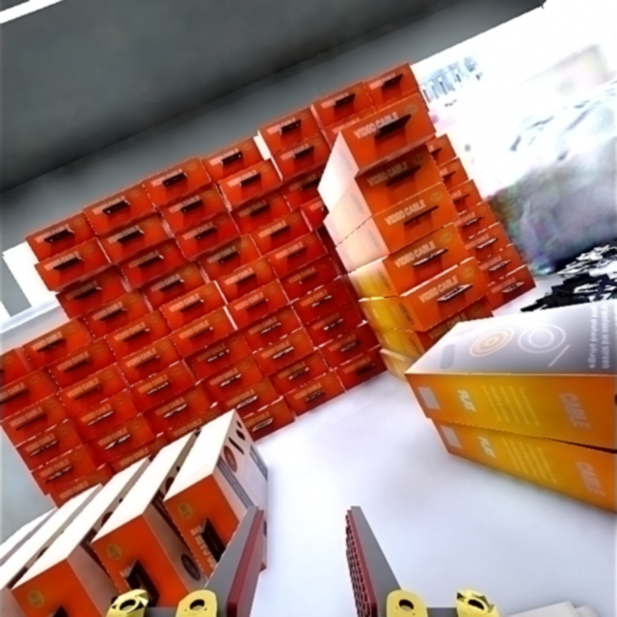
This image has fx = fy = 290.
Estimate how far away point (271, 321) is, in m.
0.508
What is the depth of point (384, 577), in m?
0.099
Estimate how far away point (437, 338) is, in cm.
34.8
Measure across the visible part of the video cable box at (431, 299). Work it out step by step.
Real size: about 17.4 cm
Endpoints: (369, 323), (485, 280)
Apparent size = sqrt((485 - 369)^2 + (323 - 280)^2) = 124 px
